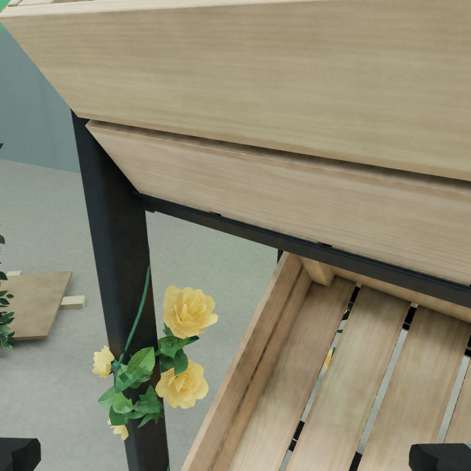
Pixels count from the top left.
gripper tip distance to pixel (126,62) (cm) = 16
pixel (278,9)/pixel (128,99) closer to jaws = pixel (278,9)
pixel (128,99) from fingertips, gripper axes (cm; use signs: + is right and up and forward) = -5, 11, 11
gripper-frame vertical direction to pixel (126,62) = up
